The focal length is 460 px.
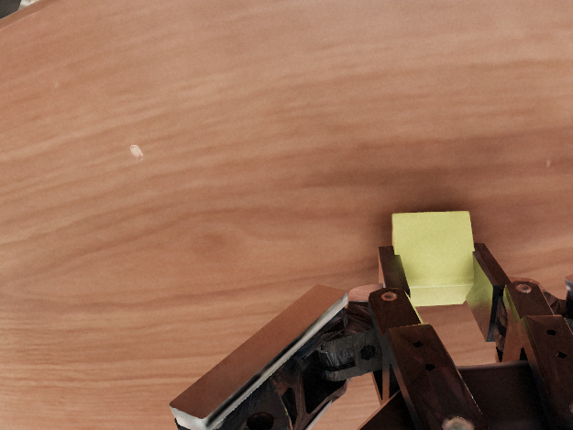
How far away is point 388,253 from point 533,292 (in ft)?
0.181

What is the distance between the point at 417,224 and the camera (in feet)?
0.525

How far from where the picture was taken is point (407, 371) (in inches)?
3.39

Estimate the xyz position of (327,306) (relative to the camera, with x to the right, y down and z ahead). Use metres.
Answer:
(0.010, 0.024, 0.115)

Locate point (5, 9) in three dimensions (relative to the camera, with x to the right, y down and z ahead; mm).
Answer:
(-621, -444, 802)

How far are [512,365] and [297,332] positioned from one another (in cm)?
5.2

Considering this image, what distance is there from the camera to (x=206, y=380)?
0.090 meters

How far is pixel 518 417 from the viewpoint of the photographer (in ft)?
0.248

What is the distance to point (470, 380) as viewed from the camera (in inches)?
3.54

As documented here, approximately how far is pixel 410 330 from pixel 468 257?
0.210ft

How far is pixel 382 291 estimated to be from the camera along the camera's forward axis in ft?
0.417

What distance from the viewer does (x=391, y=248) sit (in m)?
0.162

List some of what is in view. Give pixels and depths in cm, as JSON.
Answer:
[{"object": "yellow triangle block", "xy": [435, 249], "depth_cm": 15.5}]

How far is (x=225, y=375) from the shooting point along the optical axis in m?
0.091
